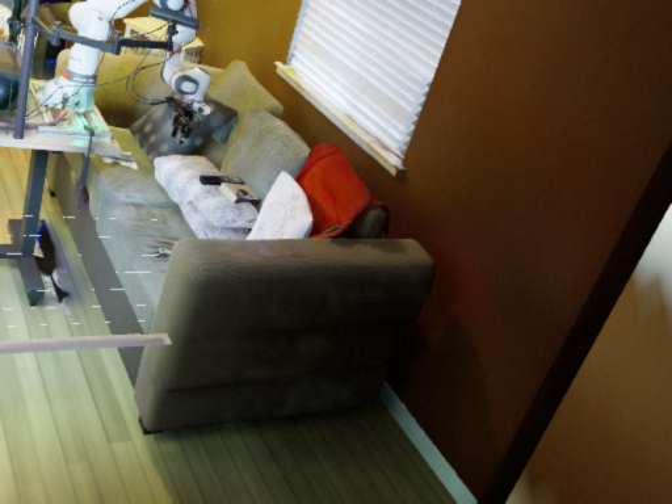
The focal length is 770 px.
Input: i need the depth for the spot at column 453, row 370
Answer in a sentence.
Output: In camera coordinates, the spot at column 453, row 370 has a depth of 305 cm.
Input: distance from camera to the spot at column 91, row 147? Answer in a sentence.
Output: Looking through the camera, the spot at column 91, row 147 is about 297 cm away.
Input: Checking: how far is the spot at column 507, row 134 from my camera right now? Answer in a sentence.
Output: From where the picture was taken, the spot at column 507, row 134 is about 281 cm away.
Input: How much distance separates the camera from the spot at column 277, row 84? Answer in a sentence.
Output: The distance between the camera and the spot at column 277, row 84 comes out to 431 cm.
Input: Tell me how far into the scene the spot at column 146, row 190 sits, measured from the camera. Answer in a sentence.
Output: The spot at column 146, row 190 lies at roughly 343 cm from the camera.
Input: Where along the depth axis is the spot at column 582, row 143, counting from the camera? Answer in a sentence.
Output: The spot at column 582, row 143 lies at roughly 253 cm from the camera.
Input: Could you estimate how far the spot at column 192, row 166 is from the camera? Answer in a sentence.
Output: Along the camera's viewing axis, the spot at column 192, row 166 is 344 cm out.
